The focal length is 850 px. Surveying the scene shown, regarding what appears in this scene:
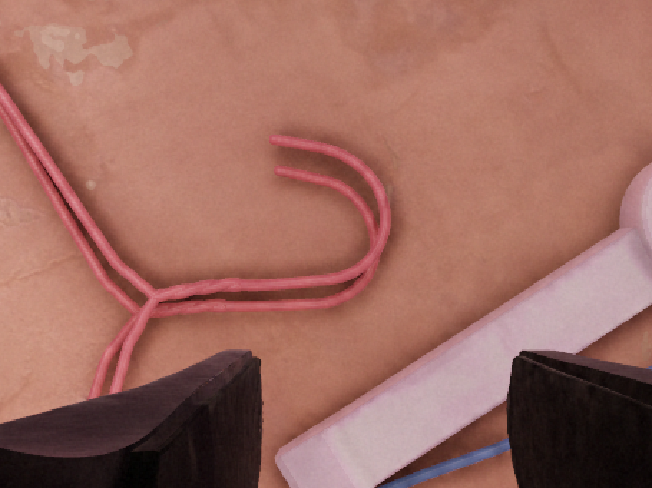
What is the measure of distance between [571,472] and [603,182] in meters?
0.281

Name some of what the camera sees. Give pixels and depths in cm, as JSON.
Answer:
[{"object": "pink hanger", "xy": [353, 160], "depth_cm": 34.0}]

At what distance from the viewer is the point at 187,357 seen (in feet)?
1.122

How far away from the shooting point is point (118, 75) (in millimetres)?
357

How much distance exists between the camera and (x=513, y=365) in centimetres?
10.6

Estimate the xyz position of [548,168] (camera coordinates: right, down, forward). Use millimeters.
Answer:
(91, -31, 346)

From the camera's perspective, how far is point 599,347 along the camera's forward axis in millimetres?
337

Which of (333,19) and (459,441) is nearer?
(459,441)

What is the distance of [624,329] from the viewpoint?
33.8 cm

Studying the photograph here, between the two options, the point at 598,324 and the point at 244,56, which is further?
the point at 244,56

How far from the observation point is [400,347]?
34.0 centimetres

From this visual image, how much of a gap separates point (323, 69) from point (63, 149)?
0.373 feet

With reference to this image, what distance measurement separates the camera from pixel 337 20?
14.02 inches

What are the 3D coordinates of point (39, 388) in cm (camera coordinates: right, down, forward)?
(-11.6, 5.9, 34.3)

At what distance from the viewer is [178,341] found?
0.343m

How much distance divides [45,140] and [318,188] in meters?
0.117

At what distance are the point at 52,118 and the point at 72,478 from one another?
34.4 cm
